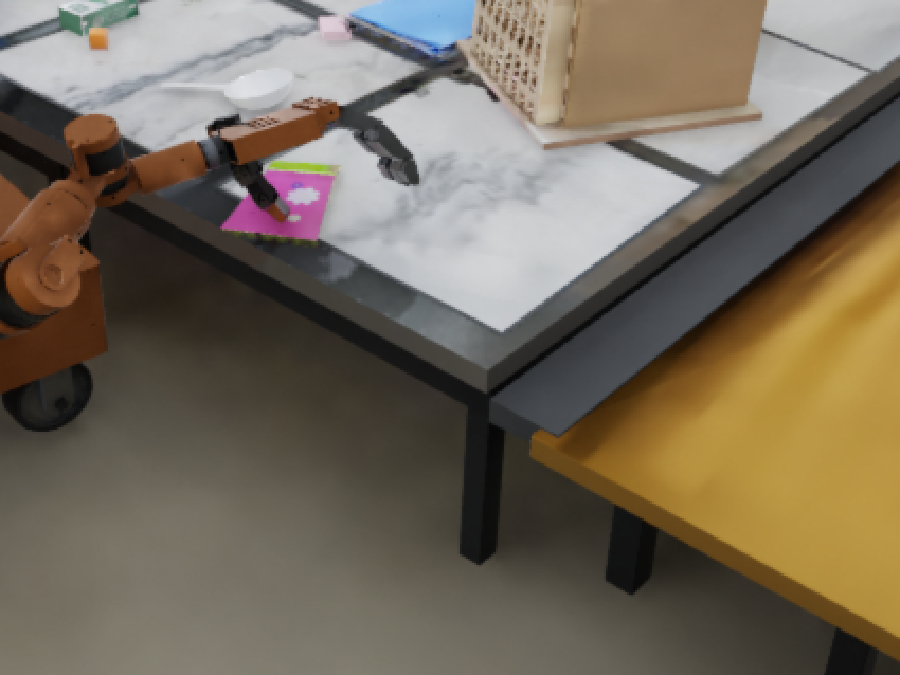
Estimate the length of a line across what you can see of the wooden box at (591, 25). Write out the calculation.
Physical span ≈ 52.7 cm
Edges: (472, 30), (764, 19)
Apparent span = √((764 − 472)² + (30 − 19)²) = 292 px
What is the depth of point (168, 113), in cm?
244.0
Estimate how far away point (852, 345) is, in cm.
220.3
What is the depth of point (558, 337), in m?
2.104
